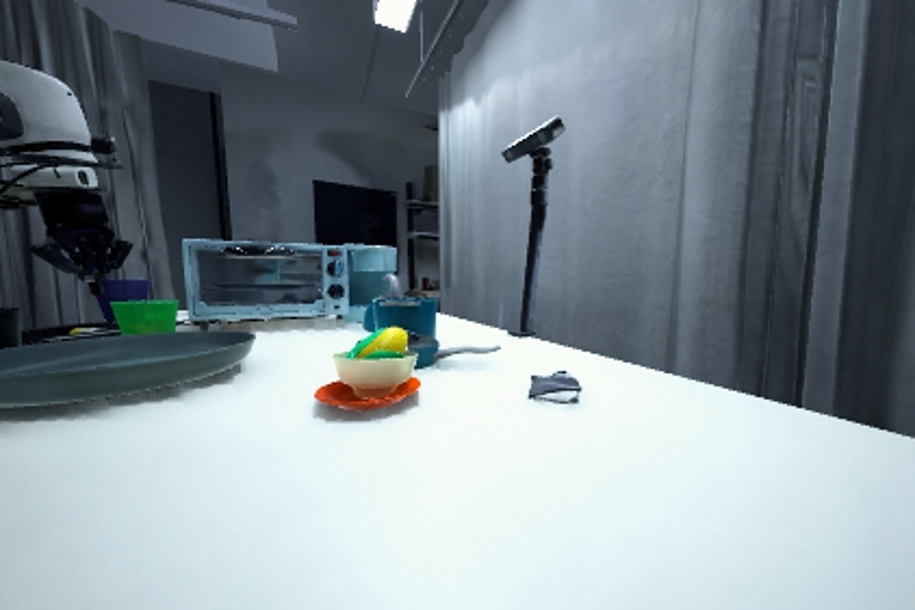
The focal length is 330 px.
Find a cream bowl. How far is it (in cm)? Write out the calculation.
Position in the image: (367, 380)
Endpoints: (338, 376), (411, 373)
Apparent size = √((411 - 338)² + (376 - 373)²) = 73 px
Actual size ≈ 6.5 cm
Distance from the camera = focal length · actual size / apparent size = 330 · 6.5 / 73 = 29.4 cm
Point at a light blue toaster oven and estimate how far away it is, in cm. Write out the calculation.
Position in the image: (343, 285)
Endpoints: (289, 243), (289, 316)
Apparent size = 316 - 243 = 73 px
Actual size ≈ 17.3 cm
Distance from the camera = focal length · actual size / apparent size = 330 · 17.3 / 73 = 78.2 cm
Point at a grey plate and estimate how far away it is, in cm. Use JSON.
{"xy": [83, 357], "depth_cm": 43.1}
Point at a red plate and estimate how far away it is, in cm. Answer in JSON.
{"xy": [341, 394], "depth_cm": 32.9}
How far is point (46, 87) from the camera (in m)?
0.513
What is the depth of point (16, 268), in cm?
165.4
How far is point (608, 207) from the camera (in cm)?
110.5
